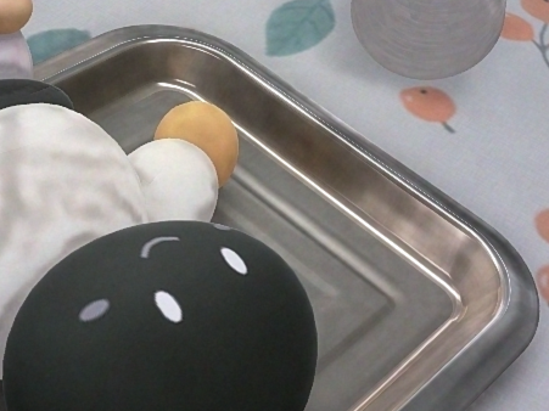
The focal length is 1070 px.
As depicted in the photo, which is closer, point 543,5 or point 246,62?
point 246,62

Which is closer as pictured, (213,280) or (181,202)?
(213,280)

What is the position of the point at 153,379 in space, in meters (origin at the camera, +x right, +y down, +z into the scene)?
(-0.026, 0.038, 0.235)

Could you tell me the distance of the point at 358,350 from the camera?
33.4 centimetres

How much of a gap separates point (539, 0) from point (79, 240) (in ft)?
1.011

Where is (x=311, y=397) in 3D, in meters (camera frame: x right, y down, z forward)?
(0.011, 0.057, 0.318)

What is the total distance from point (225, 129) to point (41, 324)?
0.389ft

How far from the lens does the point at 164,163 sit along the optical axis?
0.318m

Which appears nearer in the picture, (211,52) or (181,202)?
(181,202)

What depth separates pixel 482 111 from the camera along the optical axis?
0.437 m

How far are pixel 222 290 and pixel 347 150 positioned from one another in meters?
0.140

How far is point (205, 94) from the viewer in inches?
15.81

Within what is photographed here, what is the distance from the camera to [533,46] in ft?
1.564

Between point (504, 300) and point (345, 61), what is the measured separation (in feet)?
0.466

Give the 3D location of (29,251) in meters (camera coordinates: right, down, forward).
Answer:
(-0.061, 0.011, 0.266)

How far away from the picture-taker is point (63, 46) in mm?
412

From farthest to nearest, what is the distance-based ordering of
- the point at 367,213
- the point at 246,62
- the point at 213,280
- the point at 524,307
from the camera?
the point at 246,62, the point at 367,213, the point at 524,307, the point at 213,280

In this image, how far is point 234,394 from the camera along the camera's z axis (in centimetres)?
24.5

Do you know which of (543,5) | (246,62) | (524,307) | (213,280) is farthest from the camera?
(543,5)

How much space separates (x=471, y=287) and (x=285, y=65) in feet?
0.423

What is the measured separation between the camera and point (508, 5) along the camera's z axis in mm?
498

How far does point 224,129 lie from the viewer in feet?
1.120

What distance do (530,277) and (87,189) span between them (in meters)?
0.154
